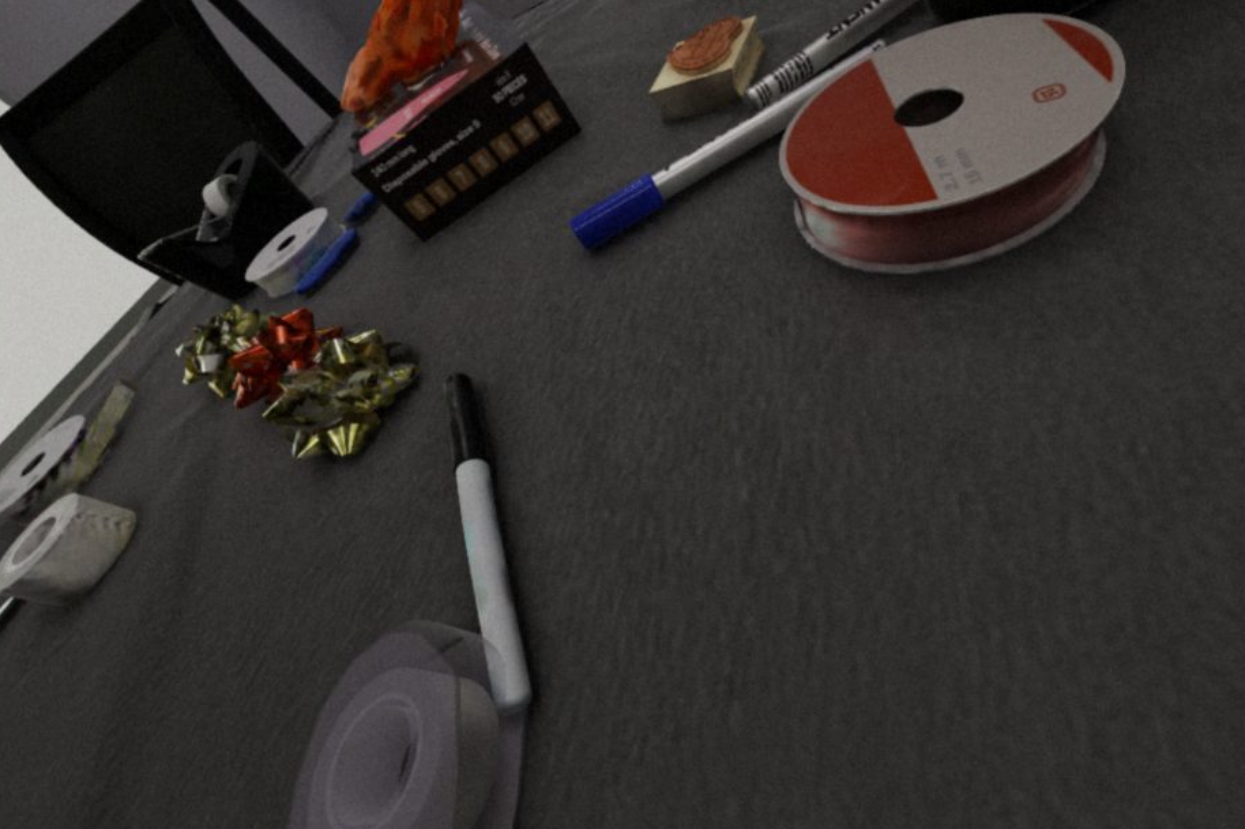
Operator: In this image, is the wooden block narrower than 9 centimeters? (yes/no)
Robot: yes
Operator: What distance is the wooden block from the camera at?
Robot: Its depth is about 26.5 centimeters.
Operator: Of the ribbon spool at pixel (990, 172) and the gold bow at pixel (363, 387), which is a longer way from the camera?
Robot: The more distant is the gold bow.
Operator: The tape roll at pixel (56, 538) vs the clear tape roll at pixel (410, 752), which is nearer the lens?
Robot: The clear tape roll is closer.
